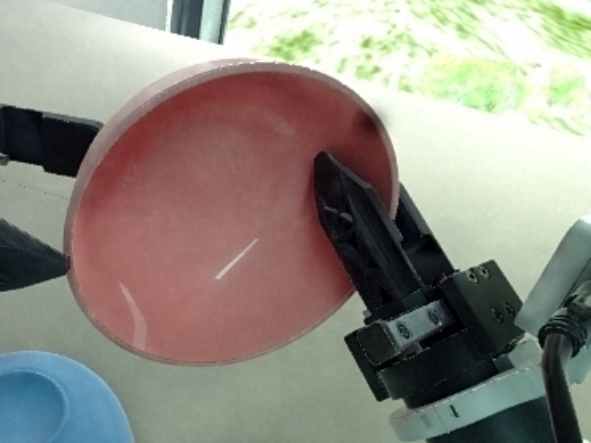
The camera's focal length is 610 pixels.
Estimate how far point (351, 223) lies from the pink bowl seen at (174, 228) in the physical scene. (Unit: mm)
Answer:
83mm
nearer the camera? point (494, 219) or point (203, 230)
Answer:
point (203, 230)
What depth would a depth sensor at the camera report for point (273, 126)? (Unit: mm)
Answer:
269mm
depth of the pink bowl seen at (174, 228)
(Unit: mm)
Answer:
278mm
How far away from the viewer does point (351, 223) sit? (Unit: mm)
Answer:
250mm
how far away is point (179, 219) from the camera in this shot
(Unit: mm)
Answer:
277mm
